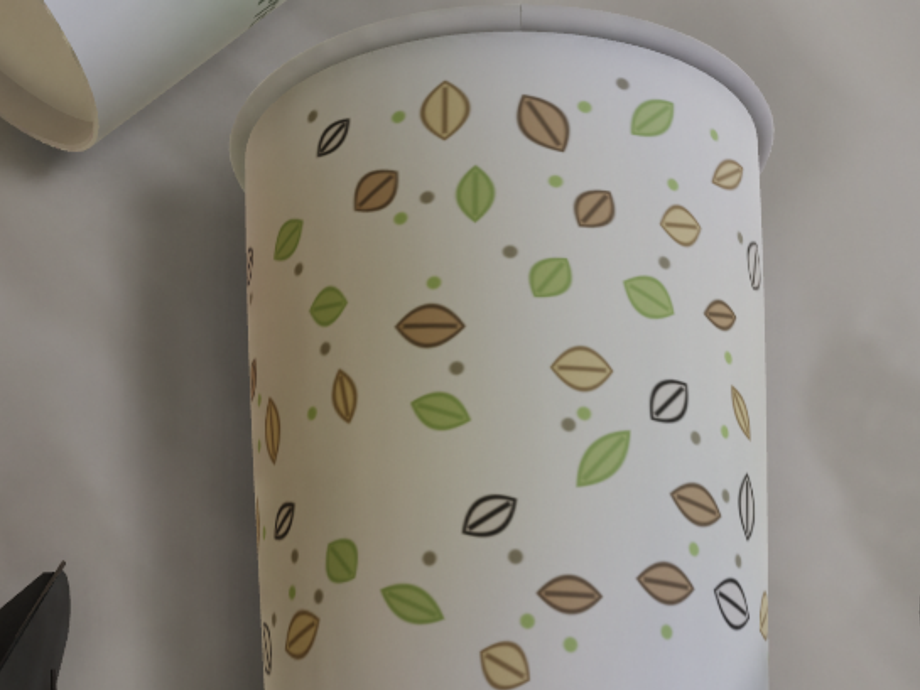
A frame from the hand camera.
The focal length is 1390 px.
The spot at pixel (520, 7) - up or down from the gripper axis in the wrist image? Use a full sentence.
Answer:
Aiming the end effector at the spot at pixel (520, 7) requires, in the camera image, a move up.
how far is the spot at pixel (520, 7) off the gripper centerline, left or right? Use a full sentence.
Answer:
The TCP must translate sideways to align with the spot at pixel (520, 7), by 0.3 cm right.
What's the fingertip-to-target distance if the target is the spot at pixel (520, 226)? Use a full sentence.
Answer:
From the fingertips, the distance to the spot at pixel (520, 226) comes to 3.5 cm.
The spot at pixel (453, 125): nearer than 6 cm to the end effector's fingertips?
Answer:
Yes.
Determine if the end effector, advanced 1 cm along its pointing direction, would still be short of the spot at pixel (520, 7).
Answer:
Yes.
